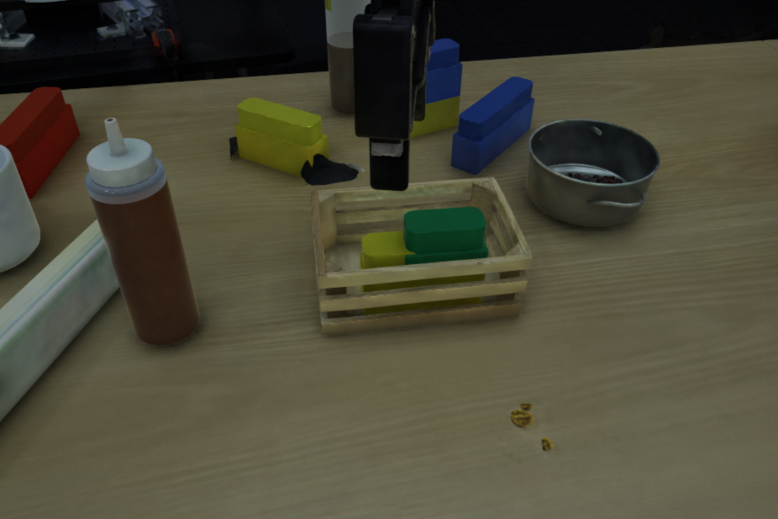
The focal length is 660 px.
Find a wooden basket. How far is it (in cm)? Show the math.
Pixel: (342, 272)
Opposite edges: (315, 263), (527, 243)
Size in the image = sqrt((527 - 315)**2 + (263 - 243)**2) = 213 px
Physical size ~ 15.9 cm
Depth = focal length * physical size / size in the image = 660 * 15.9 / 213 = 49.3 cm
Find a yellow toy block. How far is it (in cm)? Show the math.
Pixel: (267, 135)
Opposite edges: (236, 125), (328, 151)
Size in the image = sqrt((328 - 236)**2 + (151 - 125)**2) = 96 px
Physical size ~ 10.0 cm
Depth = focal length * physical size / size in the image = 660 * 10.0 / 96 = 68.8 cm
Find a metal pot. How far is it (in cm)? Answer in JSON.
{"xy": [631, 156], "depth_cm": 65.7}
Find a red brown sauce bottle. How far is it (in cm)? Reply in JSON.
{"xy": [160, 278], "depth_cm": 45.1}
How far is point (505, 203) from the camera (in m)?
0.536
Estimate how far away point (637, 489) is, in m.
0.405
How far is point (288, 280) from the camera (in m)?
0.551
